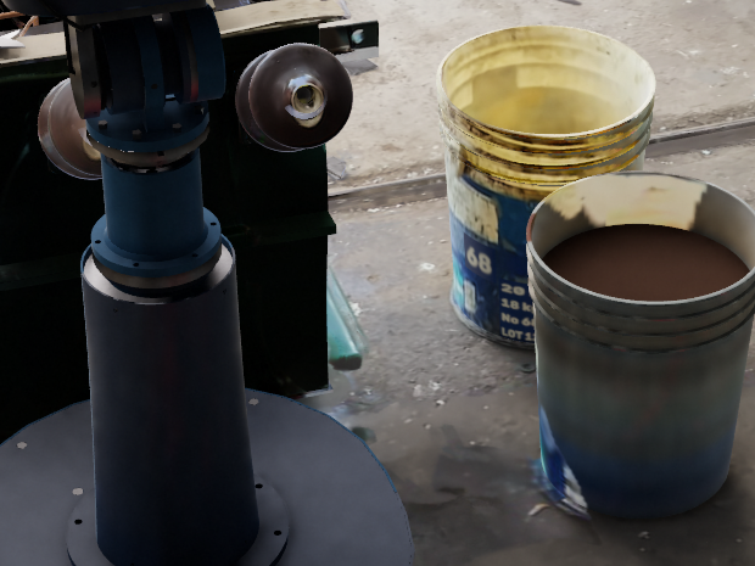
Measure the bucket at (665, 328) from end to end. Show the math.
Actual span ≈ 45.4 cm
Opposite edges: (647, 170), (647, 518)
Span in the image = 518 − 170 = 348 px
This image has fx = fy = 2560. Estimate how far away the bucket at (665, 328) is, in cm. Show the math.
Distance from the camera = focal length × actual span ÷ span in the image = 2560 × 45.4 ÷ 348 = 334.0 cm
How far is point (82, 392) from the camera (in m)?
3.342
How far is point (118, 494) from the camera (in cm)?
276.7
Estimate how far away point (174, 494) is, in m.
2.747
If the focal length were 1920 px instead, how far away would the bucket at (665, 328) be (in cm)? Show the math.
Distance from the camera = focal length × actual span ÷ span in the image = 1920 × 45.4 ÷ 348 = 250.5 cm
